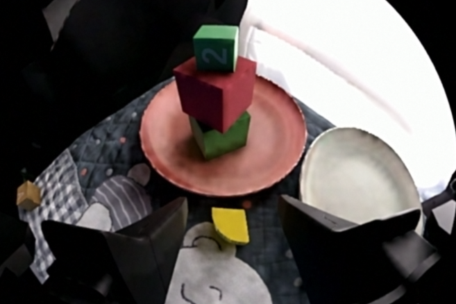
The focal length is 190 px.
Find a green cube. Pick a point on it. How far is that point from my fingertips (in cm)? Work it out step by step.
Where the fingertips would meet: at (233, 205), depth ≈ 11.0 cm
Green cube: at (214, 148), depth ≈ 19.1 cm
Ahead = object depth - fingertip depth = 19.1 - 11.0 = 8.1 cm
Right of the fingertips ≈ -1.0 cm
Down from the fingertips ≈ -4.0 cm
Straight-line distance = √(ahead² + right² + down²) = √(8.1² + (-1.0)² + (-4.0)²) = 9.1 cm
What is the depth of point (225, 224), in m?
0.149
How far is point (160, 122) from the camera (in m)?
0.233
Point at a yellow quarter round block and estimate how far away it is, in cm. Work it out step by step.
Pixel: (223, 224)
Edges: (215, 228), (246, 223)
Span in the image = √((246 - 215)² + (228 - 223)²) = 31 px
Physical span ≈ 2.6 cm
Depth = focal length · physical span / span in the image = 190 · 2.6 / 31 = 15.9 cm
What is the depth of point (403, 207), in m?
0.152
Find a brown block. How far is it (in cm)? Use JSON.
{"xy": [28, 198], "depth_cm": 16.7}
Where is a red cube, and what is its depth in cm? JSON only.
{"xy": [231, 95], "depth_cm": 13.4}
